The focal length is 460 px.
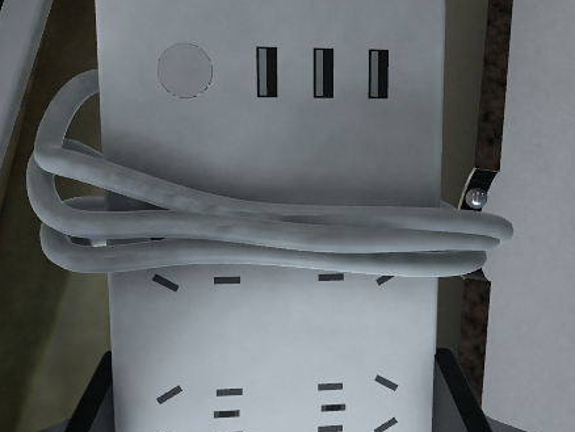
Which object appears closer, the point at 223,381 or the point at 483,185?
the point at 223,381

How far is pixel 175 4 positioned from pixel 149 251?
0.188 ft

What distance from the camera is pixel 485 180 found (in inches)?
7.55

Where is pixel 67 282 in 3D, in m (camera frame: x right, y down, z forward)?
(-0.120, 0.037, 0.252)

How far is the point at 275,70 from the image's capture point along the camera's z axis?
4.43 inches

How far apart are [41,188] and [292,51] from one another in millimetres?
67

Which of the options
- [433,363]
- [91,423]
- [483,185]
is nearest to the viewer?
[91,423]

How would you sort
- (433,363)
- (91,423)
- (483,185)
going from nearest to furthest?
(91,423), (433,363), (483,185)

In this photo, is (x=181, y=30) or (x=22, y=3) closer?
(x=181, y=30)

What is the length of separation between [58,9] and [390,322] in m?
0.277

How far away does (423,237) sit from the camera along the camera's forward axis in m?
0.108

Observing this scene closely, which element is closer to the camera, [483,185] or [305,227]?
[305,227]

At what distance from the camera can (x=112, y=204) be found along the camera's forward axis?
110 millimetres

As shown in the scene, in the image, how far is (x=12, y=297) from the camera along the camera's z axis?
0.822ft

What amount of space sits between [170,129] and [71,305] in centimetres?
17.9

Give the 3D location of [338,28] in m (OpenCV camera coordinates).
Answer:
(0.012, -0.045, 0.114)

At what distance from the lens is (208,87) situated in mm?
111

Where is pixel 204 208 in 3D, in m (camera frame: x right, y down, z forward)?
(-0.019, -0.002, 0.105)

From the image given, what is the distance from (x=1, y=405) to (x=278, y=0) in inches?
9.74

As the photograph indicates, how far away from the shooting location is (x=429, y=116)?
0.118m

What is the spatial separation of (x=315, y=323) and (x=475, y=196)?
0.106m

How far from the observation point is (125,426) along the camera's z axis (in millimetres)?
115

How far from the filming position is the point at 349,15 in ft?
0.373
